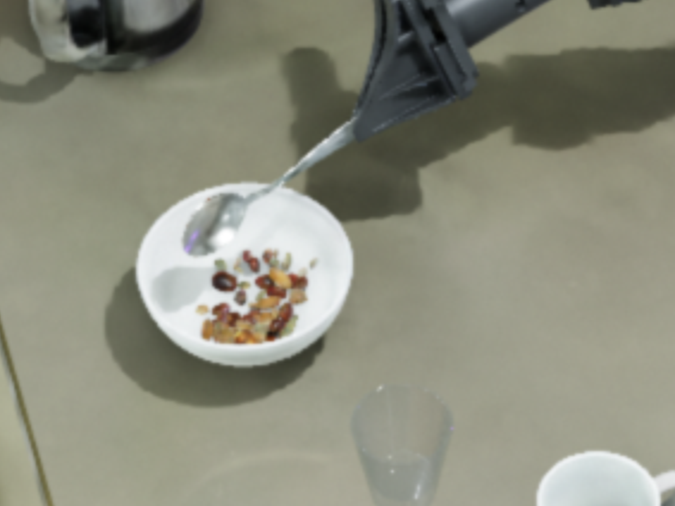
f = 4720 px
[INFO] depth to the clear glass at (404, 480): 3.45 meters
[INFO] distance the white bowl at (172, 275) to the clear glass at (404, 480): 0.28 meters
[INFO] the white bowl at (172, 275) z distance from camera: 3.61 meters
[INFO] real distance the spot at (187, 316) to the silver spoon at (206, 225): 0.09 meters
